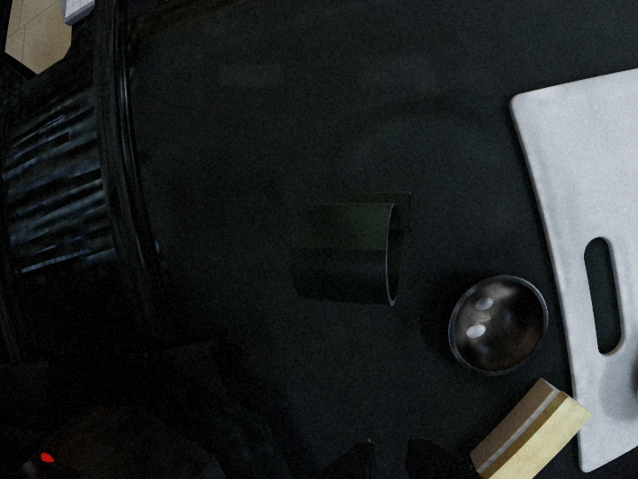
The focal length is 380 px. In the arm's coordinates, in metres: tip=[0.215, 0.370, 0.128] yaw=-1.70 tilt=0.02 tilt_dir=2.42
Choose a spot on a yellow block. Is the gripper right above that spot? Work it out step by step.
Yellow block: pixel (504, 463)
Spot straight below the gripper: (384, 355)
Gap right in the image ≈ 0.069 m
Gap up in the image ≈ -0.064 m
Image right, in the arm's axes = (cos(yaw), sin(yaw)) = (cos(-1.70), sin(-1.70)) = (-0.129, -0.992)
Image up, in the arm's axes = (-sin(yaw), cos(yaw)) = (0.992, -0.129)
Move = gap right · image right + gap up · image up = 0.069 · (-0.129, -0.992) + (-0.064) · (0.992, -0.129) = (-0.072, -0.060) m
New position = tip + move = (0.215, 0.370) + (-0.072, -0.060) = (0.143, 0.310) m
Distance to move = √((-0.072)² + (-0.060)²) = 0.094 m
Lined up (within 0.02 m)? 0.094 ≥ 0.02, so no
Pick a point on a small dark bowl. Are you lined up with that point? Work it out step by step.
Small dark bowl: pixel (500, 305)
Spot straight below the gripper: (384, 355)
Gap right in the image ≈ 0.067 m
Gap up in the image ≈ 0.029 m
Image right, in the arm's axes = (cos(yaw), sin(yaw)) = (cos(-1.70), sin(-1.70)) = (-0.129, -0.992)
Image up, in the arm's axes = (-sin(yaw), cos(yaw)) = (0.992, -0.129)
Move = gap right · image right + gap up · image up = 0.067 · (-0.129, -0.992) + 0.029 · (0.992, -0.129) = (0.020, -0.070) m
New position = tip + move = (0.215, 0.370) + (0.020, -0.070) = (0.235, 0.300) m
Distance to move = √(0.020² + (-0.070)²) = 0.073 m
Lined up (within 0.02 m)? 0.073 ≥ 0.02, so no
